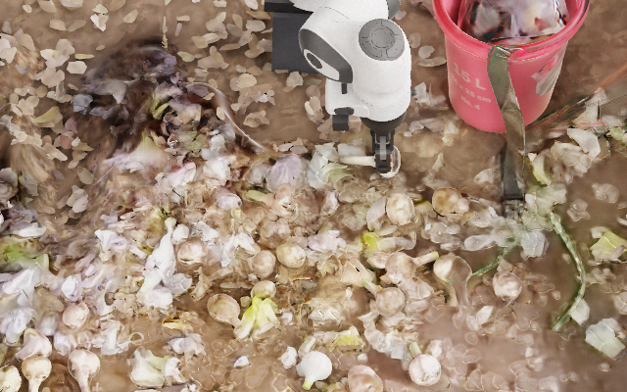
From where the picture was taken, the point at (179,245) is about 11.9 feet away.
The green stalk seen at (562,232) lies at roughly 12.1 feet from the camera.
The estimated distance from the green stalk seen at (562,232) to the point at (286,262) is 1.5 feet.
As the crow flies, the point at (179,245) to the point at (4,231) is 0.9 feet.
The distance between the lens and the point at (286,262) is 11.9 feet.
